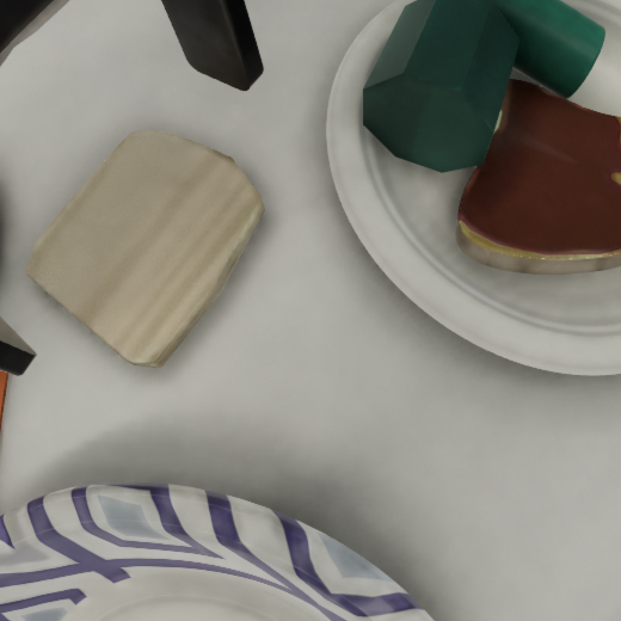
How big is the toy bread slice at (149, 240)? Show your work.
Physical span: about 7.0 cm
Edges: (83, 323), (221, 153)
Span in pixels = sqrt((221 - 83)^2 + (323 - 153)^2) = 219 px
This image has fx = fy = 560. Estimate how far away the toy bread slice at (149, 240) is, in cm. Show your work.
Distance from the camera = focal length * physical span / span in pixels = 560 * 7.0 / 219 = 17.9 cm
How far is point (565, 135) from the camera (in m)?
0.15
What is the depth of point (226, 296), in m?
0.17
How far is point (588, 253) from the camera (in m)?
0.14
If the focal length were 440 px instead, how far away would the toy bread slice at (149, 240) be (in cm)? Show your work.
Distance from the camera = focal length * physical span / span in pixels = 440 * 7.0 / 219 = 14.1 cm
